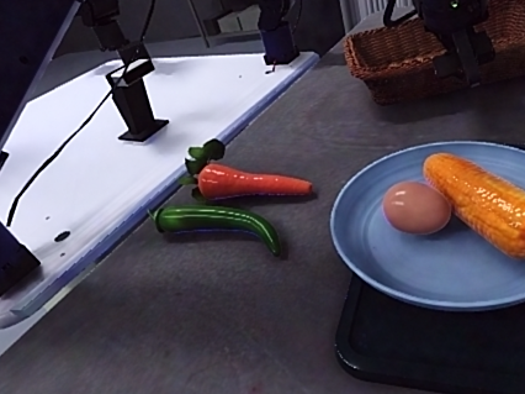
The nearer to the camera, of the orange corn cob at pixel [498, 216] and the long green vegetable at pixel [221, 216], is the orange corn cob.
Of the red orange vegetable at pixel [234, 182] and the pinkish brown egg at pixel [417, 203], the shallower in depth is the pinkish brown egg.
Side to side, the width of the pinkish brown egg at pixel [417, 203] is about 54 mm.
